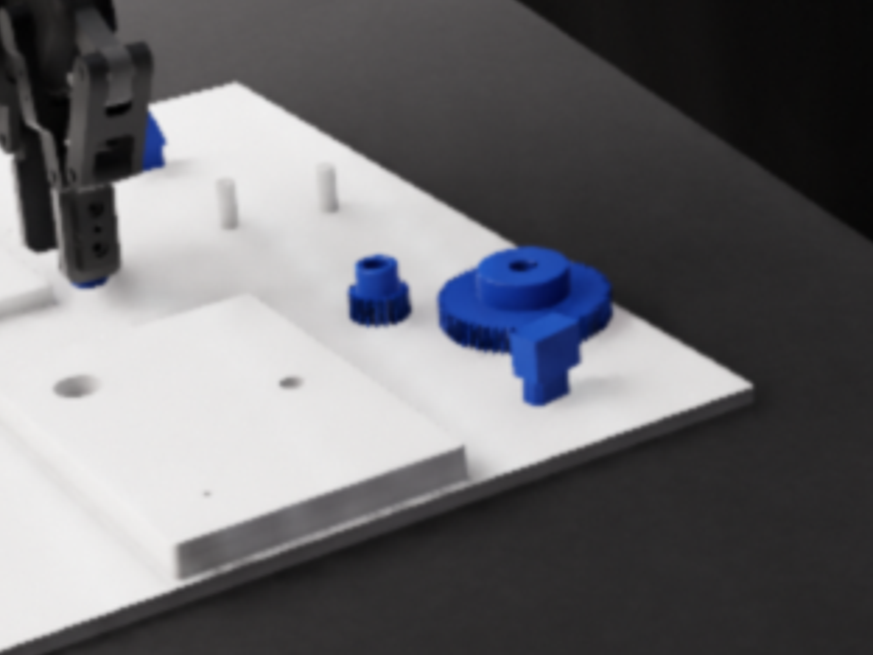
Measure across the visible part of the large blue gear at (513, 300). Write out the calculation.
Physical span ≈ 6.2 cm
Edge pixels: (439, 312), (609, 285)
Span in pixels = √((609 - 439)² + (312 - 285)²) = 172 px
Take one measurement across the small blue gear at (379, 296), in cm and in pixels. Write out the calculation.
Physical span ≈ 2.7 cm
Edge pixels: (379, 255), (379, 327)
Span in pixels = 327 - 255 = 72 px
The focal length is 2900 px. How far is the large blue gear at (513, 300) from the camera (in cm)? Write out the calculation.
Depth = focal length · physical span / span in pixels = 2900 · 6.2 / 172 = 104.5 cm
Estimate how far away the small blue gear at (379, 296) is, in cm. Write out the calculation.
Depth = focal length · physical span / span in pixels = 2900 · 2.7 / 72 = 108.8 cm
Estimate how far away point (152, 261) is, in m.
1.10
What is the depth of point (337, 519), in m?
0.91
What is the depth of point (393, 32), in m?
1.35
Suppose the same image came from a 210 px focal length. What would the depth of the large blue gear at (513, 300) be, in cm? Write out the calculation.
Depth = focal length · physical span / span in pixels = 210 · 6.2 / 172 = 7.6 cm
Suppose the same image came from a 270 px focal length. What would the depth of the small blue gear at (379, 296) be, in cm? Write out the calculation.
Depth = focal length · physical span / span in pixels = 270 · 2.7 / 72 = 10.1 cm
